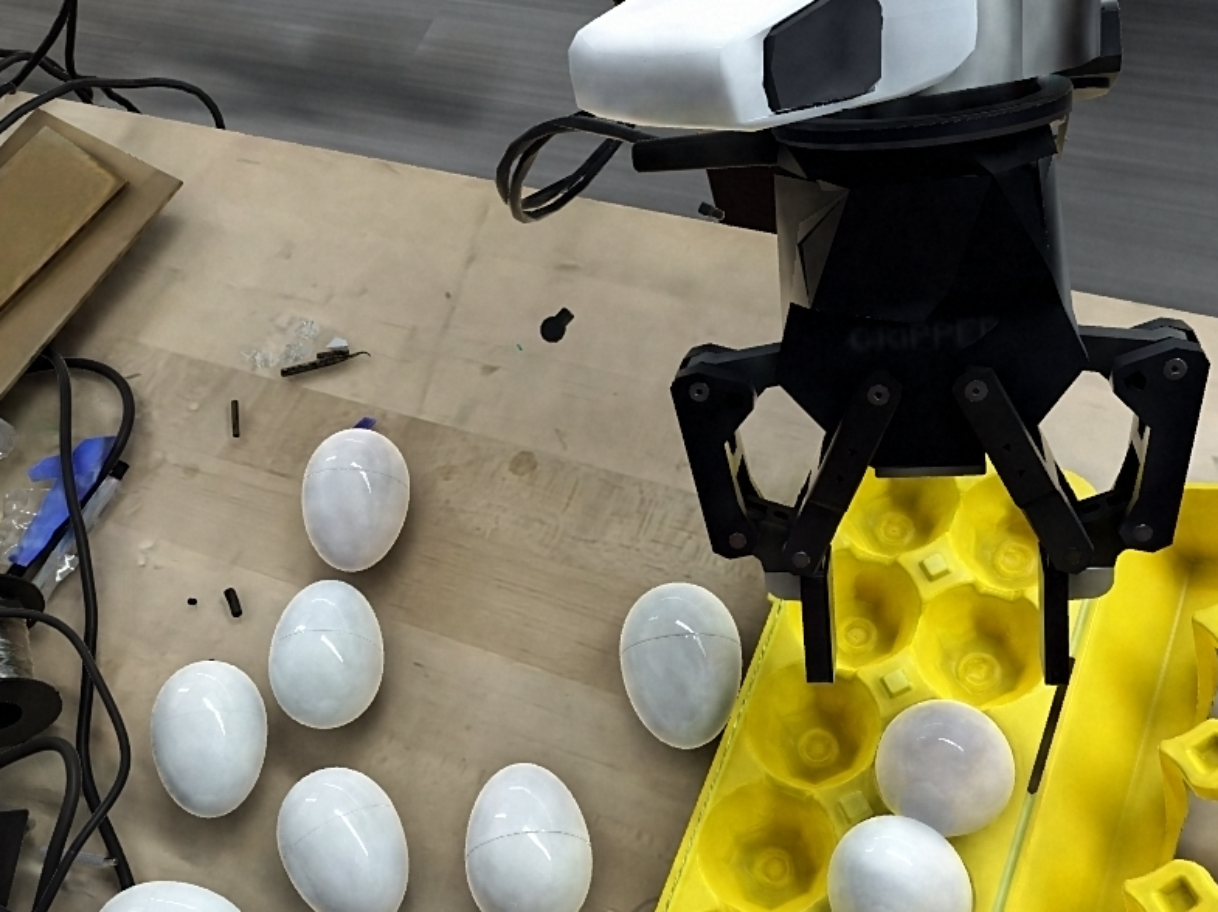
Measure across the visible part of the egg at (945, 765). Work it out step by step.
Real size ~ 4.5 cm
Edges: (881, 737), (1010, 795)
Size in pixels = sqrt((1010 - 881)**2 + (795 - 737)**2) = 141 px
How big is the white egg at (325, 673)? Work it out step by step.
Real size ~ 6.0 cm
Edges: (325, 580), (325, 728)
Size in pixels = 728 - 580 = 148 px
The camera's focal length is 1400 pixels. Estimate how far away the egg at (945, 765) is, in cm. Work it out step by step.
Distance from the camera = focal length * real size / size in pixels = 1400 * 4.5 / 141 = 44.7 cm
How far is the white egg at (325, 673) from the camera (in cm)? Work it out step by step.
Distance from the camera = focal length * real size / size in pixels = 1400 * 6.0 / 148 = 56.8 cm
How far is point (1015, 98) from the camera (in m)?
0.337
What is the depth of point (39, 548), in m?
0.631
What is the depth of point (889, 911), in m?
0.432
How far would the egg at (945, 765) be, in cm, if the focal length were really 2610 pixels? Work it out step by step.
Distance from the camera = focal length * real size / size in pixels = 2610 * 4.5 / 141 = 83.3 cm
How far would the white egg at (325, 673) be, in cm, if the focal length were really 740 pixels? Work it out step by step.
Distance from the camera = focal length * real size / size in pixels = 740 * 6.0 / 148 = 30.0 cm
